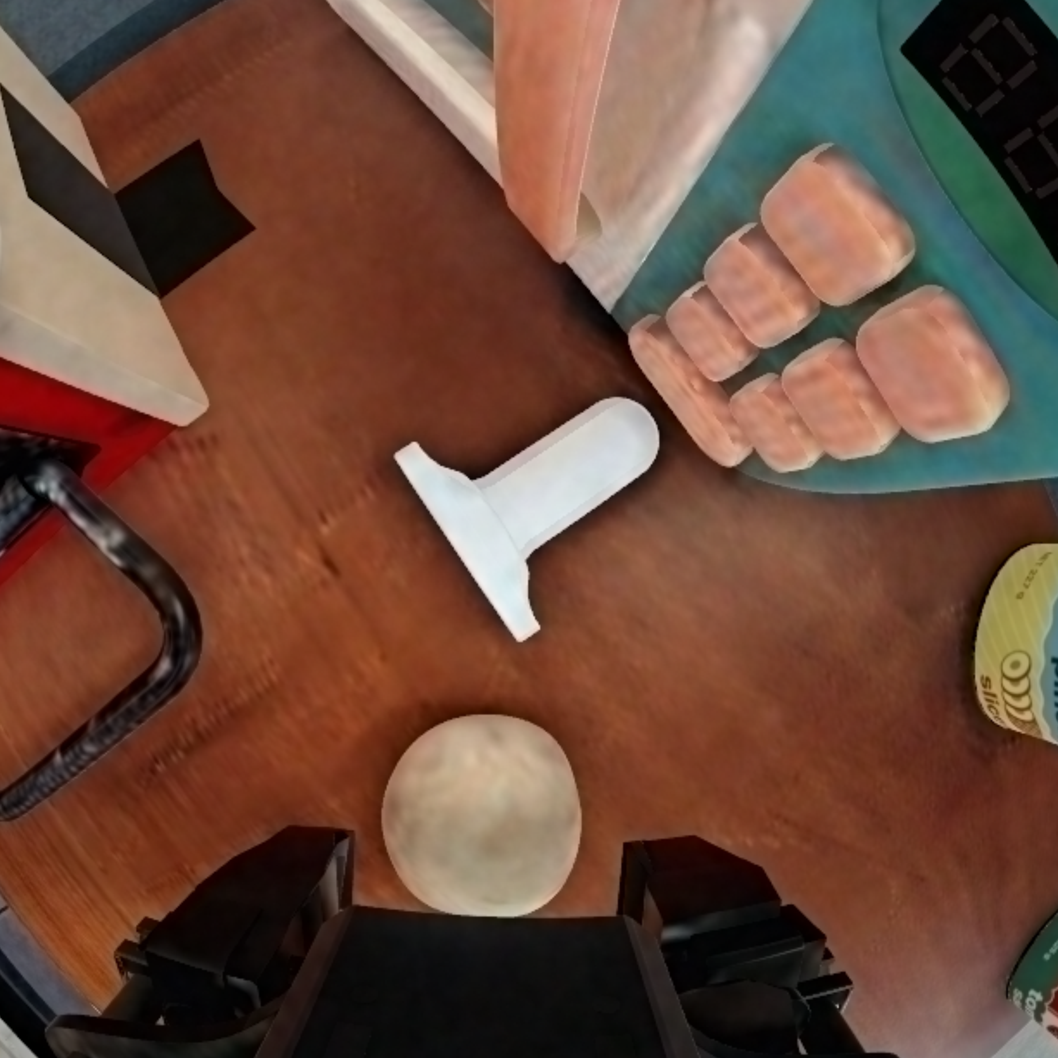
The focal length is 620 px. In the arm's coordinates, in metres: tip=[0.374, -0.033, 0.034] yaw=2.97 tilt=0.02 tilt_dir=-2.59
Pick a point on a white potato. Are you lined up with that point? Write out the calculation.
White potato: pixel (494, 836)
Spot straight below the gripper: (484, 854)
Offset right in the picture ≈ 0.002 m
Offset up in the picture ≈ 0.004 m
Picture right, in the arm's axes = (cos(yaw), sin(yaw)) = (cos(2.97), sin(2.97)) = (-0.985, 0.171)
Picture up, in the arm's axes = (-sin(yaw), cos(yaw)) = (-0.171, -0.985)
Move = offset right × picture right + offset up × picture up = 0.002 × (-0.985, 0.171) + 0.004 × (-0.171, -0.985) = (-0.003, -0.004) m
Target = tip + move = (0.374, -0.033) + (-0.003, -0.004) = (0.371, -0.037) m
Length of the move = √((-0.003)² + (-0.004)²) = 0.005 m
Lined up (within 0.02 m)? 0.005 < 0.02, so yes
